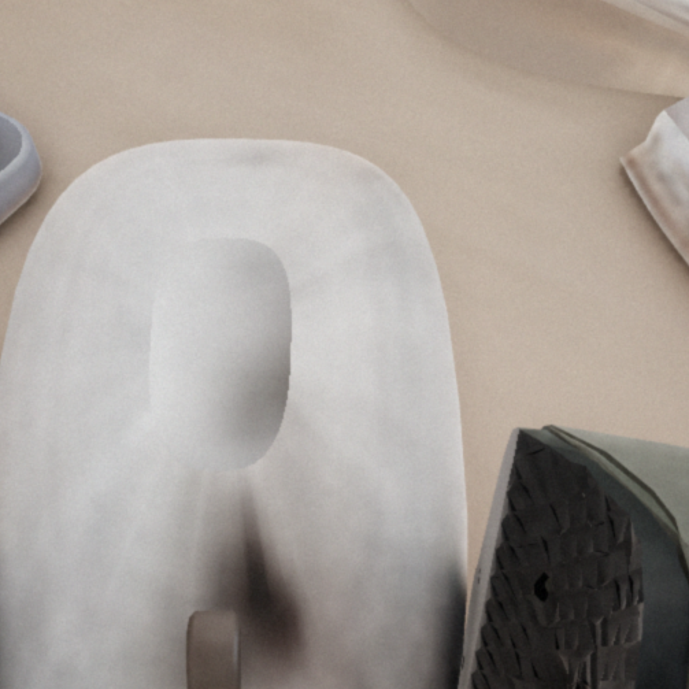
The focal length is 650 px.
[request] From the camera's point of view, which is nearer: the surface at 303,226 or the white computer mouse at 177,681?
[reply] The white computer mouse at 177,681
[request] For this image, determine the depth of the surface at 306,223. (Unit: mm)
[reply] 93 mm
[request] What's the depth to the surface at 504,369? (Unit: mm)
[reply] 147 mm
[request] Depth of the surface at 107,81 from the viewer? (Unit: mm)
[reply] 190 mm
[request] So how far away from us is the surface at 428,588 in this picture? (Unit: mm)
[reply] 71 mm
